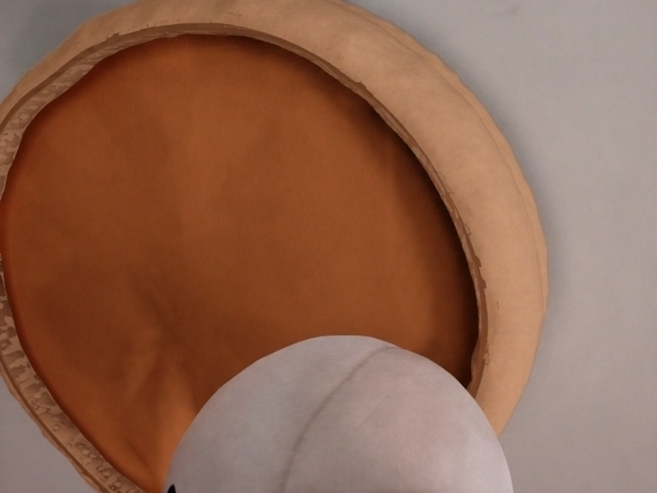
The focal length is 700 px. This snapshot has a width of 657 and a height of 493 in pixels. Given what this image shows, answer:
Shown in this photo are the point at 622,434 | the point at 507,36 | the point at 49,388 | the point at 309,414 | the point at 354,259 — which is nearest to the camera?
the point at 309,414

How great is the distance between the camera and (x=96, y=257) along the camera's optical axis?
260 millimetres

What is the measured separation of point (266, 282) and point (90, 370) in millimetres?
95

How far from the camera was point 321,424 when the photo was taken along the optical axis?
0.444 feet

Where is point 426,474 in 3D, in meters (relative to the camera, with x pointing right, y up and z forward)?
(0.019, -0.043, 0.132)

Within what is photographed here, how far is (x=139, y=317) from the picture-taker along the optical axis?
0.262 metres

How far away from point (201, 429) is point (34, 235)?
15.7 centimetres

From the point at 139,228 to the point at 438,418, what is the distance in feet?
0.479

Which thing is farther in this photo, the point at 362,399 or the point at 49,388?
the point at 49,388

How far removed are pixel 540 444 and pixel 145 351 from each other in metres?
0.161

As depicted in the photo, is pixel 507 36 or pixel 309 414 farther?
pixel 507 36

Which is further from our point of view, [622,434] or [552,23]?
[622,434]

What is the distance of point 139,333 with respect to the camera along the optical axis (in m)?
0.264

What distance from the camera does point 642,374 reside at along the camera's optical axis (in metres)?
0.256

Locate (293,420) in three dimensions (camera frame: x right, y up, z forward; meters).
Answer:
(-0.007, -0.034, 0.137)

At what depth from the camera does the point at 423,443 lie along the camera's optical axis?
136 millimetres

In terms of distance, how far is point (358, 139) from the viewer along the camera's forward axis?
0.703ft

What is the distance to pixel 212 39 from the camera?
0.745 ft

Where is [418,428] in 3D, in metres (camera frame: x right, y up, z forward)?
(0.018, -0.036, 0.138)

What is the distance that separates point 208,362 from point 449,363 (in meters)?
0.089

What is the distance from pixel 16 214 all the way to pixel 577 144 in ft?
0.706

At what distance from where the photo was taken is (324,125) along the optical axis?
8.51 inches

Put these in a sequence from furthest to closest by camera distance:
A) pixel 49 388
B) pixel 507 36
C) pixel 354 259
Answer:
1. pixel 49 388
2. pixel 507 36
3. pixel 354 259
